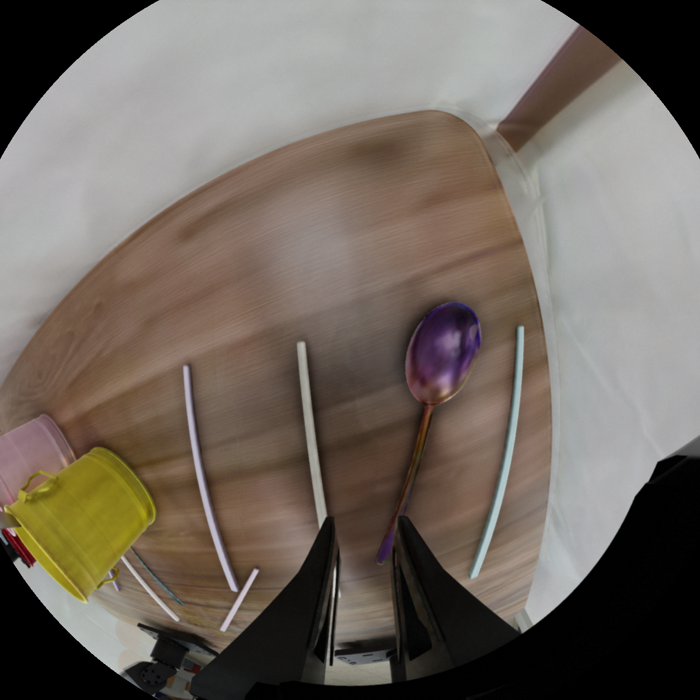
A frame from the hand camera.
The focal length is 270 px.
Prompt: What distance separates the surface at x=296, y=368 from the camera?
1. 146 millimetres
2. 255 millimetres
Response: 1

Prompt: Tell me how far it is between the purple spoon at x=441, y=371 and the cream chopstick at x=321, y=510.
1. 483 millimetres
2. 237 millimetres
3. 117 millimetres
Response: 3

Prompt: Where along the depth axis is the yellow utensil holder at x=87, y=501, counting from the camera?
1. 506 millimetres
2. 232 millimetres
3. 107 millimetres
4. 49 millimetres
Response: 3

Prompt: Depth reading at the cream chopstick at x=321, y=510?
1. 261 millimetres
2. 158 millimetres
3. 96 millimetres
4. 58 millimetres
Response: 2

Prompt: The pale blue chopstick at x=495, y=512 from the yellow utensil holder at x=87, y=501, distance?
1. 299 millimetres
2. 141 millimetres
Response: 1

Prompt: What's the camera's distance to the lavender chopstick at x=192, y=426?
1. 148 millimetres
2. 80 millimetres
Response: 1

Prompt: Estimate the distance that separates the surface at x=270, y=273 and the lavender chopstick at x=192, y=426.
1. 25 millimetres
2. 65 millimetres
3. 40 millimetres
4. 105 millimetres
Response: 4

